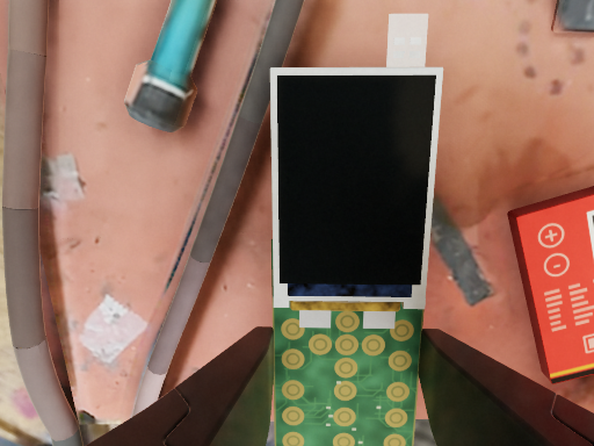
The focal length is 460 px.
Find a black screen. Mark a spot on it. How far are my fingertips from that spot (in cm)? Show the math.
Where the fingertips would meet: pixel (340, 349), depth ≈ 10.6 cm
Black screen: pixel (333, 143), depth ≈ 8.9 cm
Forward = object depth − fingertip depth = 8.9 − 10.6 = -1.7 cm
Right of the fingertips ≈ -0.3 cm
Down from the fingertips ≈ -4.4 cm
Total distance = √(forward² + right² + down²) = √((-1.7)² + (-0.3)² + (-4.4)²) = 4.7 cm
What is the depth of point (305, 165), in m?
0.090
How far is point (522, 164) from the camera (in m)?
0.121
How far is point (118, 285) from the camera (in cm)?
13.2
